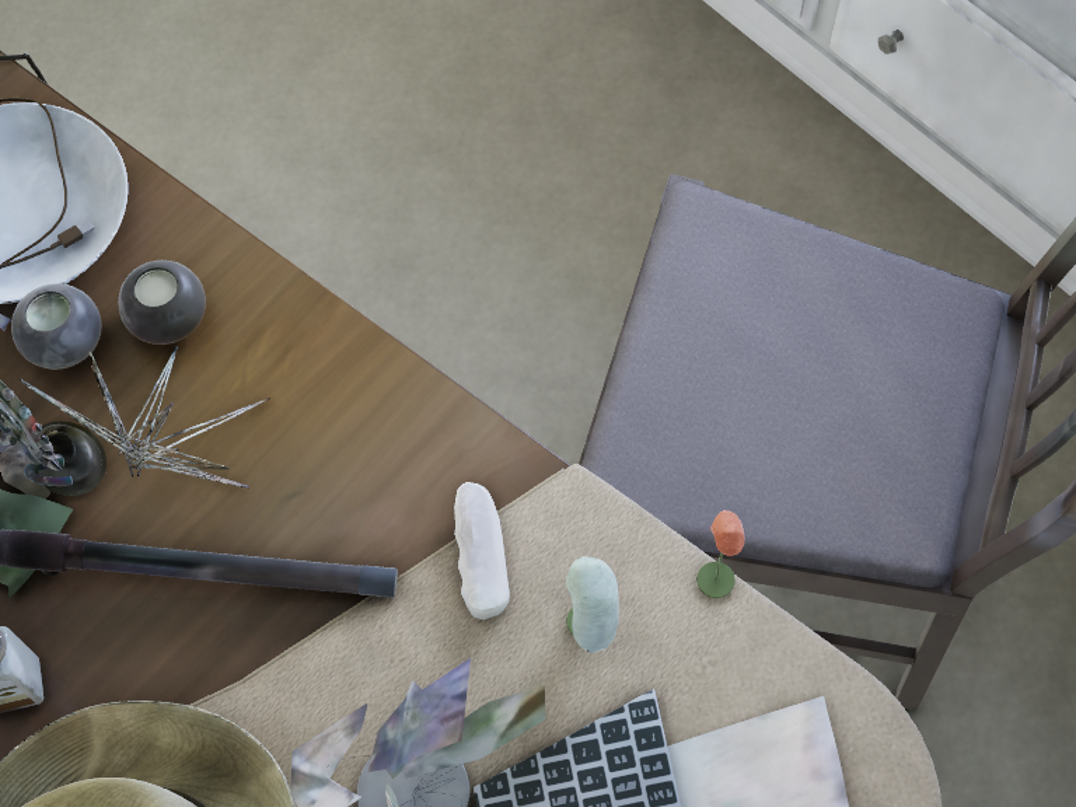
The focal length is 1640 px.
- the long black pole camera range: 4.5 ft.
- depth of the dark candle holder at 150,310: 4.7 ft.
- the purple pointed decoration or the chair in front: The purple pointed decoration.
